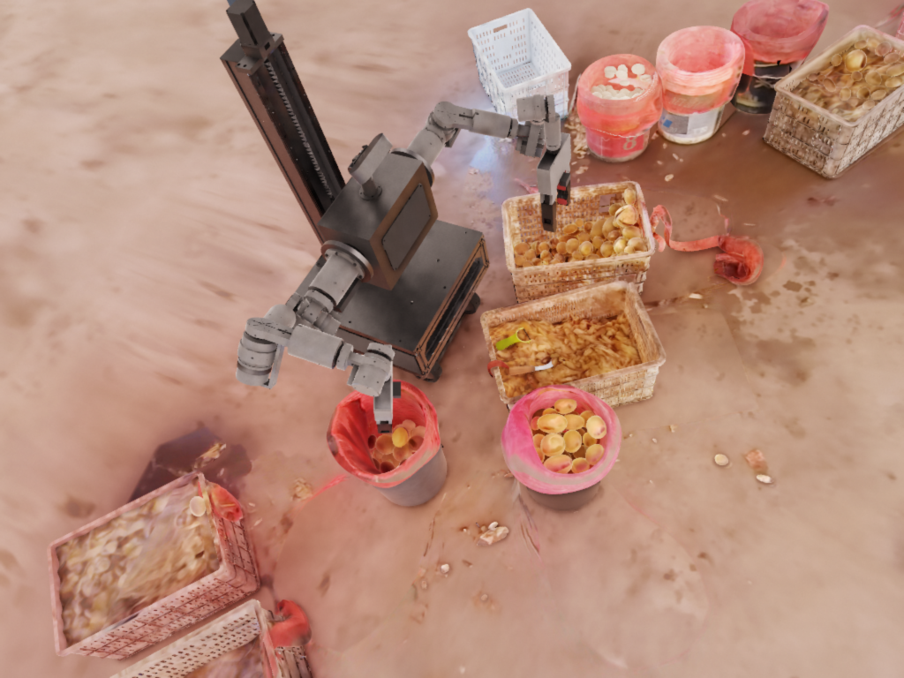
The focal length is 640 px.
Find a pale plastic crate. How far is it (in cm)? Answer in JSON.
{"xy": [554, 74], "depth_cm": 279.1}
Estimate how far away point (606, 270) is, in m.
2.272
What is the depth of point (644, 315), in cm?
208.2
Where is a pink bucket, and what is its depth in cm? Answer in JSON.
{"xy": [697, 95], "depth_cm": 257.8}
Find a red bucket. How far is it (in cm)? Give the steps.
Pixel: (621, 127)
Edges: (619, 54), (619, 162)
Apparent span = 162 - 54 = 108 px
Actual span: about 44.1 cm
Distance from the camera = focal length * actual span / apparent span = 640 * 44.1 / 108 = 261.3 cm
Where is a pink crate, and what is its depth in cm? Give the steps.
Pixel: (145, 621)
Edges: (111, 512), (173, 634)
Apparent span = sqrt((173 - 111)^2 + (634 - 512)^2) = 137 px
Actual span: about 44.5 cm
Distance from the camera = focal length * actual span / apparent span = 640 * 44.5 / 137 = 207.9 cm
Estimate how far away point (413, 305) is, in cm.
209.4
